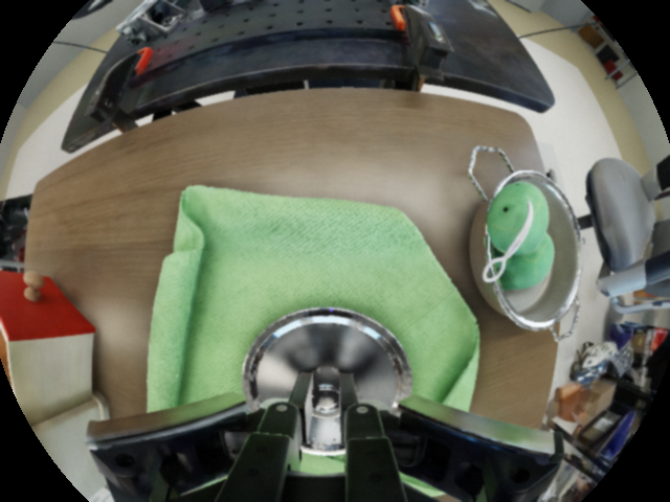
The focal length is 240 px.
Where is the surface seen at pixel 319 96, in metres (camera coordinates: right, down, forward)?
(-0.011, -0.109, 0.147)

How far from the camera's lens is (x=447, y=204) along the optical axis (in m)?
0.14

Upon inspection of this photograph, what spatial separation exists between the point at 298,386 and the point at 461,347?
9.9 centimetres

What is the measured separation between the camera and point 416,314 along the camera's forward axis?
0.427ft

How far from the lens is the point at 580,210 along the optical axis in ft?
2.85

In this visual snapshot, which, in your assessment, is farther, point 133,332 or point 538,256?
point 133,332

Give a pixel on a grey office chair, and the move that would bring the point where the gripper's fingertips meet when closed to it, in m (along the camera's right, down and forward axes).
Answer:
(600, 185), offset (0.716, -0.250, 0.232)

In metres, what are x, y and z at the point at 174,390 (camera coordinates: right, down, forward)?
(-0.100, 0.087, 0.110)

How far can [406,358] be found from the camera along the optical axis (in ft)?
0.39

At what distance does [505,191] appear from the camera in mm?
99

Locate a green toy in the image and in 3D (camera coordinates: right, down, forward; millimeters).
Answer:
(518, 253), at (90, 1, 96)

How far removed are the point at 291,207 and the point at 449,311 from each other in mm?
108

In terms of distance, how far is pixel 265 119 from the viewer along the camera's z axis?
14.5 cm

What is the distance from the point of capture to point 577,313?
10.7 cm

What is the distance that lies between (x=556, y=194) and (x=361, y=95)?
0.15 m

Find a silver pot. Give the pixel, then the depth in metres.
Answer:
(553,304), 0.114 metres

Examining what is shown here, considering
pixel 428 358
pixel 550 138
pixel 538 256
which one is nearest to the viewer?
pixel 538 256

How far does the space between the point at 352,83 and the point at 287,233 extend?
0.88 metres

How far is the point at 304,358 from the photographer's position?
0.12 metres

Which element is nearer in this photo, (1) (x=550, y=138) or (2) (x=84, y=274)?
(2) (x=84, y=274)
